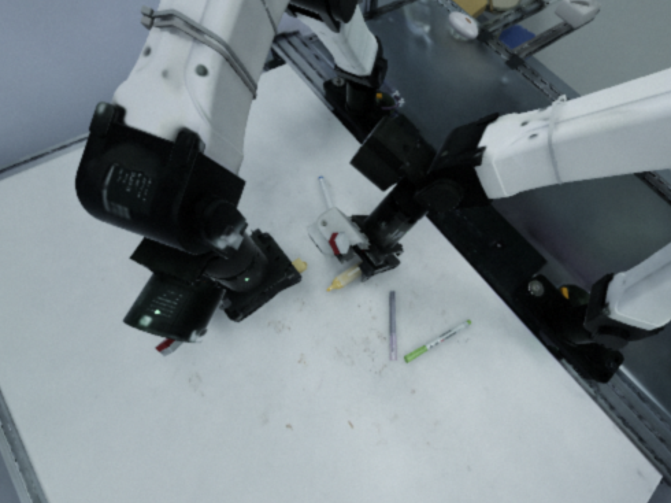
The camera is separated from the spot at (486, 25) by 31 inches.
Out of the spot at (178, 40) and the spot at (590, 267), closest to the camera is the spot at (178, 40).
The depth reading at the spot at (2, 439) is 17 inches.
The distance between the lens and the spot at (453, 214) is 21 inches.
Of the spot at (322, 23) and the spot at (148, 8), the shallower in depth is the spot at (148, 8).
